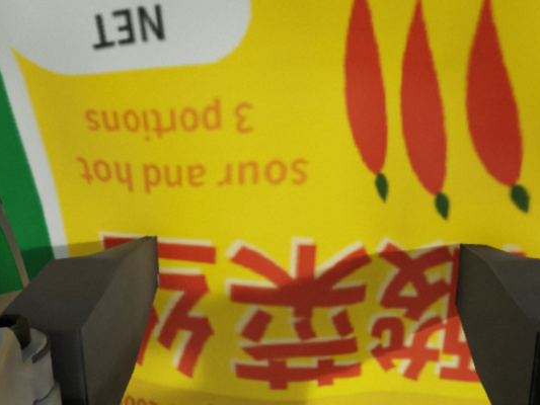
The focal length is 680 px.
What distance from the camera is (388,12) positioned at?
121mm

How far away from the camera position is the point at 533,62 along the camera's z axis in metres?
0.119

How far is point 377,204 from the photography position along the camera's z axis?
0.131 meters

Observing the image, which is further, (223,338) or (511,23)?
(223,338)

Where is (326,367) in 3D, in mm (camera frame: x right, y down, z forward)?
(12, 34, 141)

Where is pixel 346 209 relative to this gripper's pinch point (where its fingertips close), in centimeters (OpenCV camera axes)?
(0.8, -0.6, -1.5)

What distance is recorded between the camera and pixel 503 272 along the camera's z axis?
0.105 meters

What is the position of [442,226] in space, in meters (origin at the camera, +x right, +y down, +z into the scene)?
(0.033, 0.005, 0.128)

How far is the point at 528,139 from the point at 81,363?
0.086 m

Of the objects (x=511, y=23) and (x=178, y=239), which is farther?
(x=178, y=239)

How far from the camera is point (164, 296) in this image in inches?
5.59

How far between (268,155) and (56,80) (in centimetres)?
4.1

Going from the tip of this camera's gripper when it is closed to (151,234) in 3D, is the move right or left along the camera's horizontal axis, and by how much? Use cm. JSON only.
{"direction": "left", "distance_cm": 3.1}

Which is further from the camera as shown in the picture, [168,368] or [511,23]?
[168,368]

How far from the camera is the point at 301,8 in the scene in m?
0.123

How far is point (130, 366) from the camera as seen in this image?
11.4cm

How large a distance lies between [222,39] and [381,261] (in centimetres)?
5.2

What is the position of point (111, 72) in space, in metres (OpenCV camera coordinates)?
(-0.029, -0.024, 0.125)

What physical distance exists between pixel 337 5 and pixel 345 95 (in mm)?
17

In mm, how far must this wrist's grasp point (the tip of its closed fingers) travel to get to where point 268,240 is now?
16

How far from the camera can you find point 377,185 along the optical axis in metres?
0.131

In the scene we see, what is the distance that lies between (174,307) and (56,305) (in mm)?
48

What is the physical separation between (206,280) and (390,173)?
0.042 meters

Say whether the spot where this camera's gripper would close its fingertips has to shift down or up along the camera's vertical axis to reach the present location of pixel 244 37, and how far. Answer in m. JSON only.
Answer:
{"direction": "up", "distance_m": 0.038}

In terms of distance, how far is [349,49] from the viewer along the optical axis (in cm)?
12.5
